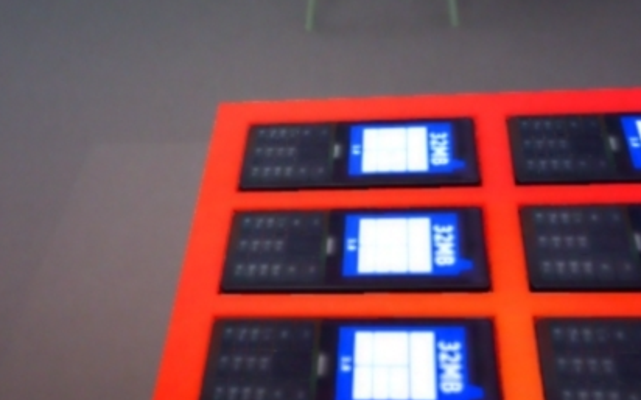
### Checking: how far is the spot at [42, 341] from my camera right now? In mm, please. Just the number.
1571

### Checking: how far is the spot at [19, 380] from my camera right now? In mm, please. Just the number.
1511

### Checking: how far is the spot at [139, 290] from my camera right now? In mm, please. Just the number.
1647

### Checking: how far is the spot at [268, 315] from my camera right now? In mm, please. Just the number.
454

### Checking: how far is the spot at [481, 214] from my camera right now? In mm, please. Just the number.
491

